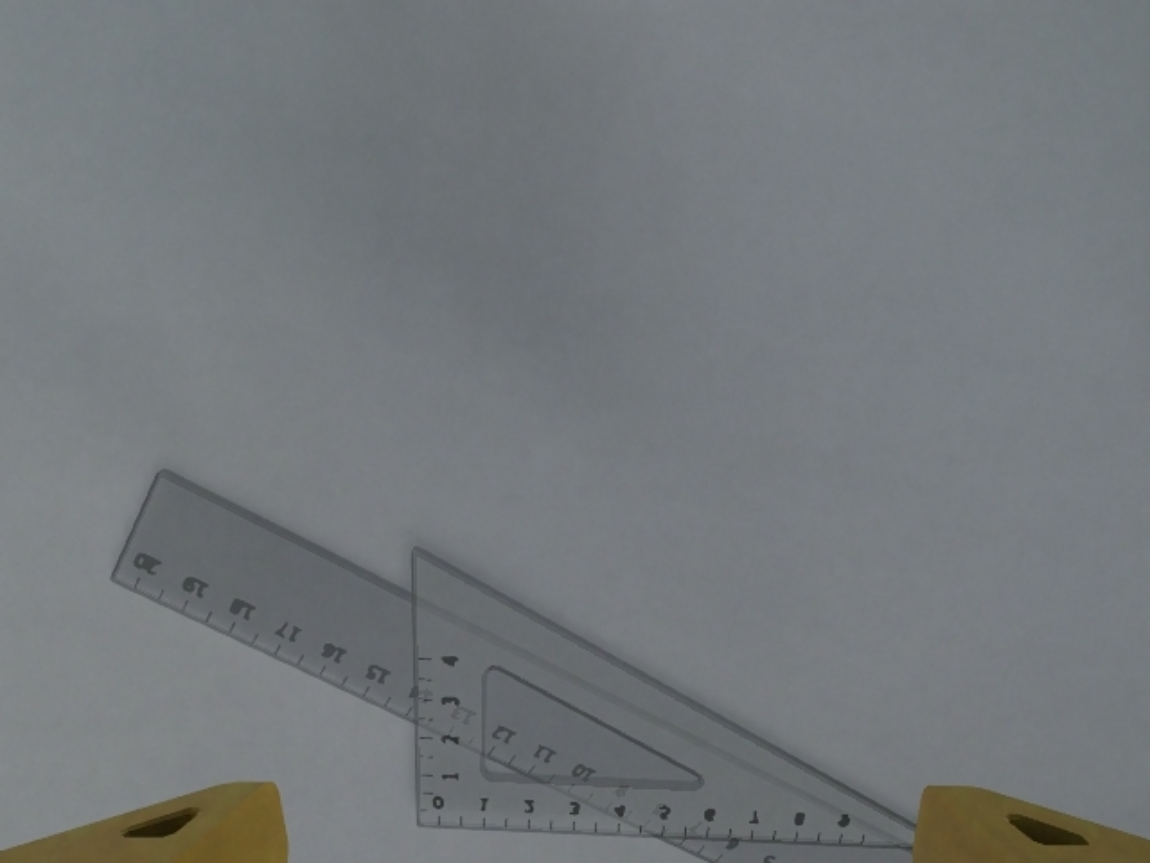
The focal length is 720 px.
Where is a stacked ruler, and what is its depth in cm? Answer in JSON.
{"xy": [363, 619], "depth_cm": 14.5}
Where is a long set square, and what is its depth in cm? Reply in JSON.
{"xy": [468, 608], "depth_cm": 14.2}
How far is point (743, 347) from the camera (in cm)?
12.8
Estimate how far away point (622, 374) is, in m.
0.130
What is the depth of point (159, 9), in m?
0.111
